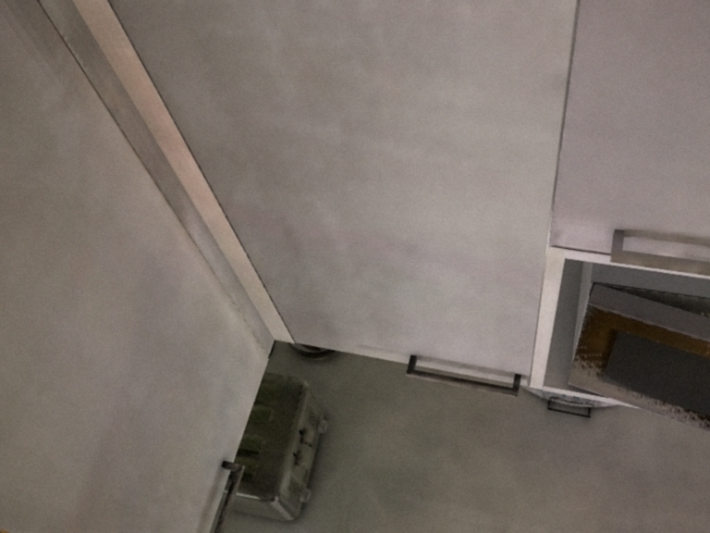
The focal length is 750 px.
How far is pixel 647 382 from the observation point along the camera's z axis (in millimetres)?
1006

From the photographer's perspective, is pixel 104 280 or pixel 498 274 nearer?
pixel 104 280

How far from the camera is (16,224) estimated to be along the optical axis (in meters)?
0.637

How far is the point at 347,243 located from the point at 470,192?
210 mm

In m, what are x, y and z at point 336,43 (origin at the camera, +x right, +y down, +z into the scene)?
(-0.015, -0.184, 0.619)

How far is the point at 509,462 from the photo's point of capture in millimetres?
1594

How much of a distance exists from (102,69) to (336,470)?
3.739ft

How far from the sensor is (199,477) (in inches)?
41.84

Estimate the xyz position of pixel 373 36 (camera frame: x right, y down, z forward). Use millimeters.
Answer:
(15, -184, 601)

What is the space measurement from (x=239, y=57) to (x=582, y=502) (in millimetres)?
1231

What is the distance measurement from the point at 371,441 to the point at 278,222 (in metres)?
0.881

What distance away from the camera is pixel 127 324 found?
823 millimetres

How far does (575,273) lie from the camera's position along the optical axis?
122.2 cm

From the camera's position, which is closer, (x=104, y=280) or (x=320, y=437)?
(x=104, y=280)

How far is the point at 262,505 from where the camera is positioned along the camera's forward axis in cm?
148.3

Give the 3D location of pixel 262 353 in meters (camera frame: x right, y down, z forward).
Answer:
(-0.150, 0.141, 1.222)

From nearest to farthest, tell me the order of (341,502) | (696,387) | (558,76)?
(558,76) < (696,387) < (341,502)

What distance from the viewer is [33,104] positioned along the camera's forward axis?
0.635 meters

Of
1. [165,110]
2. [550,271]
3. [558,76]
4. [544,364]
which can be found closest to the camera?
[558,76]

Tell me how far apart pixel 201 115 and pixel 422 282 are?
1.150 feet

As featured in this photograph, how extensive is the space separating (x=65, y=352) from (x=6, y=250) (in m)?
0.136

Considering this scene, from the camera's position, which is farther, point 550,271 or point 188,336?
point 188,336

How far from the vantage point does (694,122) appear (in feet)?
1.925
